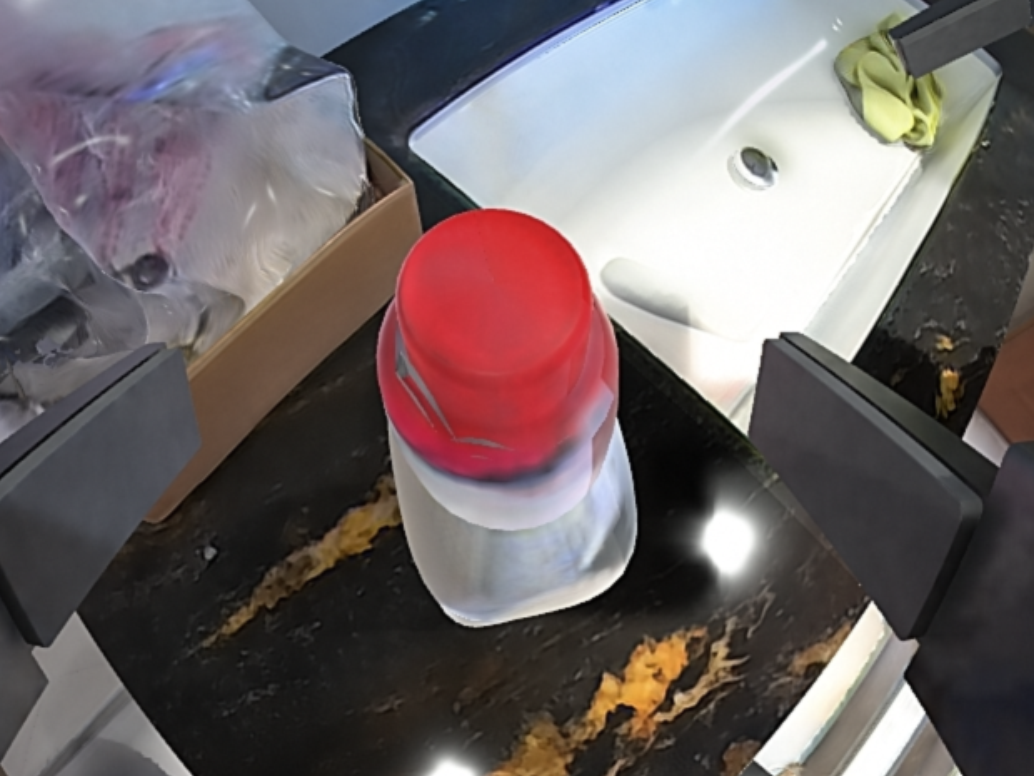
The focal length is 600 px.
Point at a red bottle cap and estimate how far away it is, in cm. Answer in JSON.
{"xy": [529, 304], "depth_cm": 6.5}
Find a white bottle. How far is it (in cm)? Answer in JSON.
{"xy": [451, 548], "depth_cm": 10.9}
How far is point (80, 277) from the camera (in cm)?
26.2
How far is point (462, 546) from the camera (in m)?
0.11
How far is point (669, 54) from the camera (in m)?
0.53
